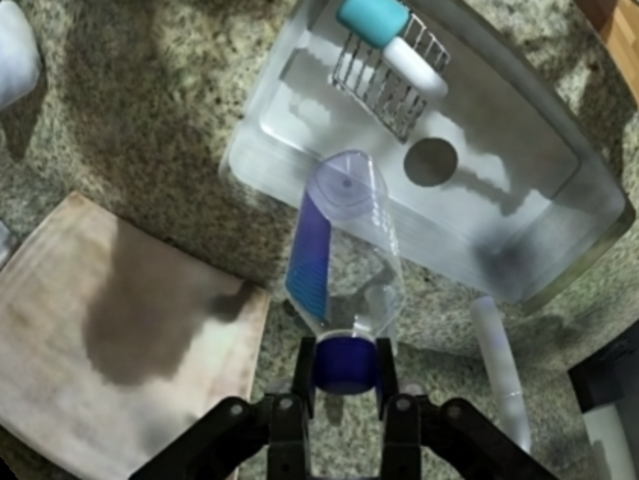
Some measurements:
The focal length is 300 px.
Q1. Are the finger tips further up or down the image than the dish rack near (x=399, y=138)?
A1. down

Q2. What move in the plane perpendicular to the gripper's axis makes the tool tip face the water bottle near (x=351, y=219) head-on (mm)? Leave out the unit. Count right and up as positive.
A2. [3, 55]

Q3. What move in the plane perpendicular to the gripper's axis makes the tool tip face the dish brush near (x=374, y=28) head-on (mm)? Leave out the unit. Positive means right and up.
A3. [23, 193]

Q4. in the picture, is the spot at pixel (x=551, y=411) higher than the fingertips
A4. no

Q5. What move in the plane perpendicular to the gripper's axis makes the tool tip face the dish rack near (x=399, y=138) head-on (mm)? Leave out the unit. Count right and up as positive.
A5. [62, 88]

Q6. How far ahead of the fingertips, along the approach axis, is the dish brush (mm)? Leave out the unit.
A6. 149

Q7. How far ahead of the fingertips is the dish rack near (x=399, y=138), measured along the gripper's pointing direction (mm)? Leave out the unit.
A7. 240

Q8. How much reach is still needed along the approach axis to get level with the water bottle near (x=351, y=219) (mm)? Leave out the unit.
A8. 44

